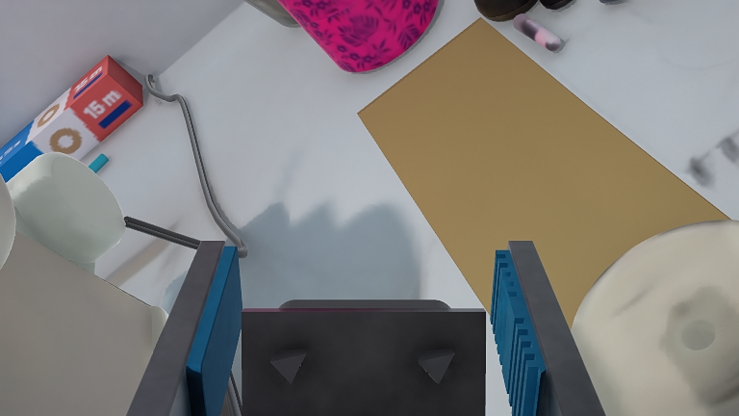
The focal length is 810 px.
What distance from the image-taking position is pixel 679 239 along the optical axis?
27.5cm

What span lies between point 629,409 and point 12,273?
24.9cm

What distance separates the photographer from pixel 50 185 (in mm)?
381

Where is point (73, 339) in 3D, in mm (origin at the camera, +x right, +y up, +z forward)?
(-127, -56, 345)

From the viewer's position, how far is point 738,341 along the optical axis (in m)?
0.242

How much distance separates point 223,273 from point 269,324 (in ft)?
0.309

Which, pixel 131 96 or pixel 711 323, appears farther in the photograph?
pixel 131 96

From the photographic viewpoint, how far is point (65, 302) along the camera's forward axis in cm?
35.7

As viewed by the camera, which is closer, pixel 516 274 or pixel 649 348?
pixel 516 274

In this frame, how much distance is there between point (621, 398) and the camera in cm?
25.4

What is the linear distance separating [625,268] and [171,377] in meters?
0.184

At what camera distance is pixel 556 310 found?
6.55 inches

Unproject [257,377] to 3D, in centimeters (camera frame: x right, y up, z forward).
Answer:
(-1.2, -1.9, 8.9)

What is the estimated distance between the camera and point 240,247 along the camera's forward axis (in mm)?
503

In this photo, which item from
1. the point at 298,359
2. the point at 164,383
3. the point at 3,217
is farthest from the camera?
the point at 3,217

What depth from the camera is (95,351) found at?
1.159 feet
